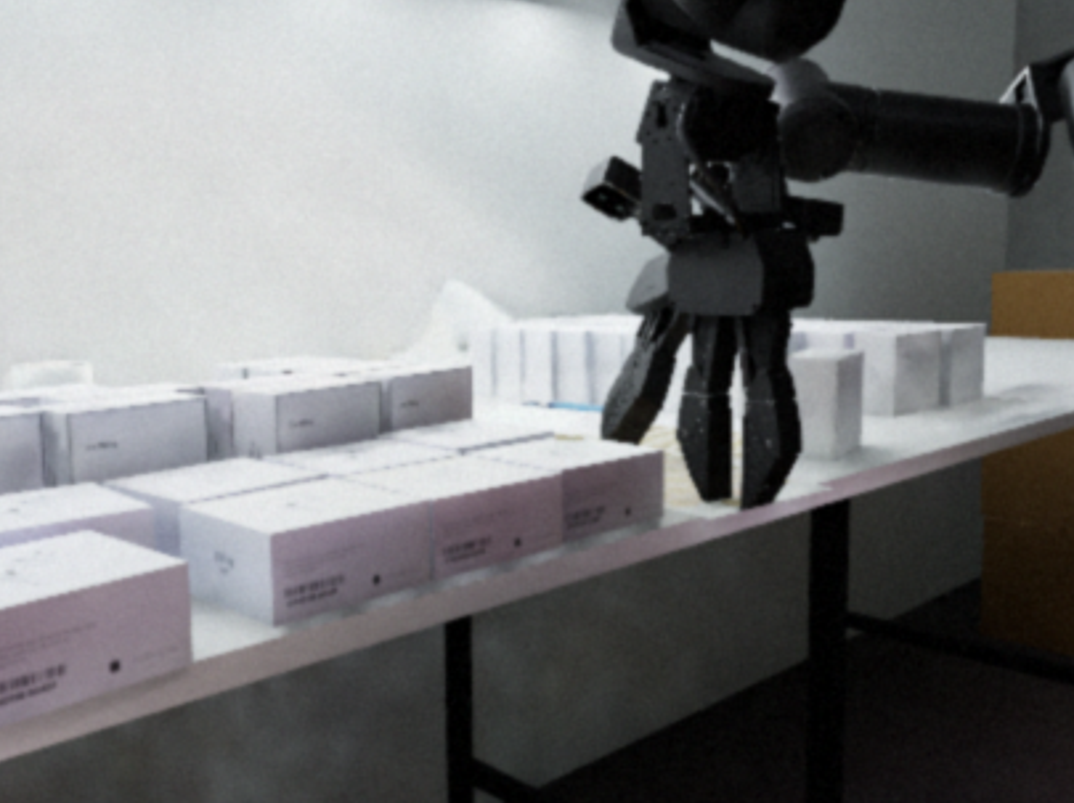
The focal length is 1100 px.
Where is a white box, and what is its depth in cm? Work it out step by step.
Pixel: (969, 385)
Opposite edges: (950, 323), (950, 405)
Size in the image = 405 - 323 = 82 px
Real size ~ 9.2 cm
Depth = focal length * real size / size in the image = 1100 * 9.2 / 82 = 123.4 cm
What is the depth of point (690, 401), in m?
0.765
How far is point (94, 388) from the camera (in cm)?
79.1
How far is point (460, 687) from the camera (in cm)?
172.4
